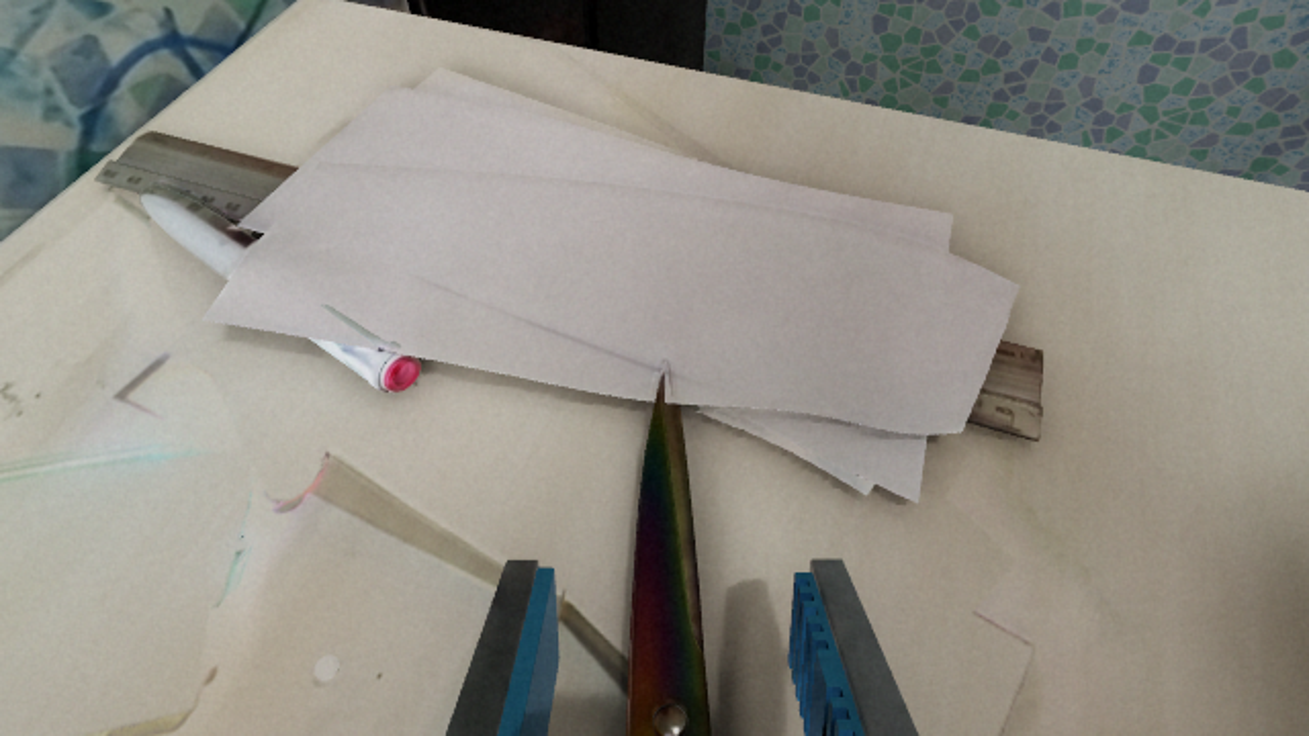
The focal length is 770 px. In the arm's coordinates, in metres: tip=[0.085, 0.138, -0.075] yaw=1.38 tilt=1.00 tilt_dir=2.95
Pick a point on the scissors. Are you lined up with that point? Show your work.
Scissors: at (667, 606)
Going straight down, the gripper lands at: (671, 651)
Offset right in the picture ≈ -0.001 m
Offset up in the picture ≈ 0.010 m
Picture right, in the arm's axes = (cos(yaw), sin(yaw)) = (cos(1.38), sin(1.38)) = (0.190, 0.982)
Picture up, in the arm's axes = (-sin(yaw), cos(yaw)) = (-0.982, 0.190)
Move = offset right × picture right + offset up × picture up = -0.001 × (0.190, 0.982) + 0.010 × (-0.982, 0.190) = (-0.010, 0.001) m
Goal = tip + move = (0.085, 0.138) + (-0.010, 0.001) = (0.075, 0.139) m
Length of the move = √((-0.010)² + 0.001²) = 0.010 m
Lined up (within 0.02 m)? 0.010 < 0.02, so yes
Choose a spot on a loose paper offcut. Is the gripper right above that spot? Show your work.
Loose paper offcut: at (502, 131)
Going straight down, the gripper lands at: (671, 651)
Offset right in the picture ≈ -0.058 m
Offset up in the picture ≈ 0.184 m
Picture right, in the arm's axes = (cos(yaw), sin(yaw)) = (cos(1.38), sin(1.38)) = (0.190, 0.982)
Picture up, in the arm's axes = (-sin(yaw), cos(yaw)) = (-0.982, 0.190)
Move = offset right × picture right + offset up × picture up = -0.058 × (0.190, 0.982) + 0.184 × (-0.982, 0.190) = (-0.192, -0.022) m
Goal = tip + move = (0.085, 0.138) + (-0.192, -0.022) = (-0.107, 0.116) m
Length of the move = √((-0.192)² + (-0.022)²) = 0.193 m
Lined up (within 0.02 m)? 0.193 ≥ 0.02, so no
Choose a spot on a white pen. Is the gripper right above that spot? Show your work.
White pen: at (228, 250)
Going straight down, the gripper lands at: (671, 651)
Offset right in the picture ≈ -0.130 m
Offset up in the picture ≈ 0.116 m
Picture right, in the arm's axes = (cos(yaw), sin(yaw)) = (cos(1.38), sin(1.38)) = (0.190, 0.982)
Picture up, in the arm's axes = (-sin(yaw), cos(yaw)) = (-0.982, 0.190)
Move = offset right × picture right + offset up × picture up = -0.130 × (0.190, 0.982) + 0.116 × (-0.982, 0.190) = (-0.139, -0.106) m
Goal = tip + move = (0.085, 0.138) + (-0.139, -0.106) = (-0.054, 0.032) m
Length of the move = √((-0.139)² + (-0.106)²) = 0.175 m
Lined up (within 0.02 m)? 0.175 ≥ 0.02, so no
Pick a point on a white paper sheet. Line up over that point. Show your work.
White paper sheet: at (477, 93)
Going straight down, the gripper lands at: (671, 651)
Offset right in the picture ≈ -0.070 m
Offset up in the picture ≈ 0.210 m
Picture right, in the arm's axes = (cos(yaw), sin(yaw)) = (cos(1.38), sin(1.38)) = (0.190, 0.982)
Picture up, in the arm's axes = (-sin(yaw), cos(yaw)) = (-0.982, 0.190)
Move = offset right × picture right + offset up × picture up = -0.070 × (0.190, 0.982) + 0.210 × (-0.982, 0.190) = (-0.220, -0.029) m
Goal = tip + move = (0.085, 0.138) + (-0.220, -0.029) = (-0.135, 0.109) m
Length of the move = √((-0.220)² + (-0.029)²) = 0.222 m
Lined up already (within 0.02 m)? 0.222 ≥ 0.02, so no
